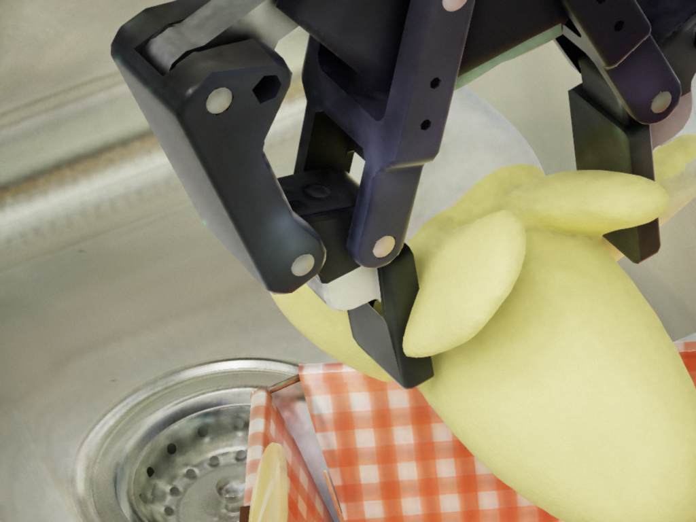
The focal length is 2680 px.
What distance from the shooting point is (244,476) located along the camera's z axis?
3.551 ft

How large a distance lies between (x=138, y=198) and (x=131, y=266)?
4.3 cm

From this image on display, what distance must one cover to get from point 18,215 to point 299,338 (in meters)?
0.153

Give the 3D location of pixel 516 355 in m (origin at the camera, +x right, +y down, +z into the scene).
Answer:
(0.034, 0.019, 0.538)

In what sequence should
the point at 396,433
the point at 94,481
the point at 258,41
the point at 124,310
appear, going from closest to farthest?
the point at 258,41 → the point at 396,433 → the point at 94,481 → the point at 124,310

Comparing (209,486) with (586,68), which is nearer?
(586,68)

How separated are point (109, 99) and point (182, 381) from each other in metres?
0.149

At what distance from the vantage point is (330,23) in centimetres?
48.9

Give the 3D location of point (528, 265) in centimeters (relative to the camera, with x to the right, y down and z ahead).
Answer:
(3.7, 0.1, 54.7)

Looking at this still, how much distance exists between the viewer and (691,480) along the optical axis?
0.529 metres

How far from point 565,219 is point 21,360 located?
0.601 m

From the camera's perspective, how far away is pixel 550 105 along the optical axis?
3.478ft

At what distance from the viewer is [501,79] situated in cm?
110.5

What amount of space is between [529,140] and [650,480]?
58.2 centimetres

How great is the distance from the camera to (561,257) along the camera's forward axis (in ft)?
1.802

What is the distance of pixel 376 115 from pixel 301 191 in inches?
0.96

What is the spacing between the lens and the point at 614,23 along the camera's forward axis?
0.520m

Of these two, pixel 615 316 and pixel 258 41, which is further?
pixel 615 316

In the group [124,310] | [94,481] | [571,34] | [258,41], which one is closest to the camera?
[258,41]

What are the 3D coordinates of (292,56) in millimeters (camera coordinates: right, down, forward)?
(-25, -92, 1206)

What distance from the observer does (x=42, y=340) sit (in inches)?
44.35

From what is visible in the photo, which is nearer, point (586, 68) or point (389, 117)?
point (389, 117)

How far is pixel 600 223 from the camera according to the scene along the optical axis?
54.4 centimetres
